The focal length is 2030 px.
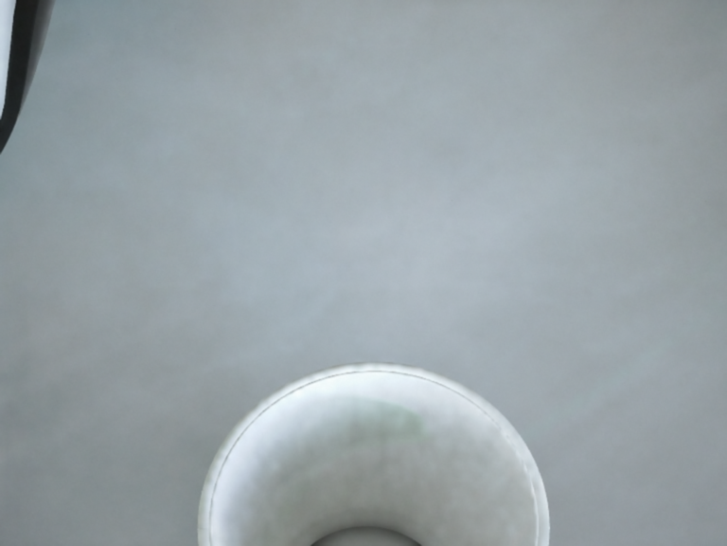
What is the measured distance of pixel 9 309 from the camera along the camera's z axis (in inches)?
24.98

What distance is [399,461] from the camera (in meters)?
0.563

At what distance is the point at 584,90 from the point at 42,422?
0.671 ft

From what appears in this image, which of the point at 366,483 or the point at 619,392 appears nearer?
the point at 366,483

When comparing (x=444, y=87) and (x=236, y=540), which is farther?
(x=444, y=87)

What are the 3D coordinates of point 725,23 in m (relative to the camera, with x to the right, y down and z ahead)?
(0.120, -0.082, 0.670)

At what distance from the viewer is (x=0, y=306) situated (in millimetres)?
635

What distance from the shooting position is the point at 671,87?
26.08 inches

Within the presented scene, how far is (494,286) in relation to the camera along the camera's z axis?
2.096ft

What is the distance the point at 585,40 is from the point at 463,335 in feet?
0.361

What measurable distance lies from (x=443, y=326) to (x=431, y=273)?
0.059ft

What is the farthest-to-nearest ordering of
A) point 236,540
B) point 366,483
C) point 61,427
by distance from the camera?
point 61,427 → point 366,483 → point 236,540

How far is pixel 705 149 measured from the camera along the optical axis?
0.655 metres

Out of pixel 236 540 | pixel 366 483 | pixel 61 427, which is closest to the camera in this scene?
pixel 236 540

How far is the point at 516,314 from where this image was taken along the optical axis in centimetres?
63.6

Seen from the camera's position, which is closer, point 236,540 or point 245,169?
point 236,540

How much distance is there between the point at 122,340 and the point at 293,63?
0.108 metres

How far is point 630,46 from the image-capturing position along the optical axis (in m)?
0.667

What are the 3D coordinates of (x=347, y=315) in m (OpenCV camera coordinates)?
(-0.005, 0.013, 0.635)

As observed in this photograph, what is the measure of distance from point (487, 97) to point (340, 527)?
0.494 ft

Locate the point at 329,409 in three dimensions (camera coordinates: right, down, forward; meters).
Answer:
(-0.009, 0.035, 0.525)

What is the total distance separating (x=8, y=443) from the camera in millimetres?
620

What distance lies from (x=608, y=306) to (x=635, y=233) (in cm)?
2.6
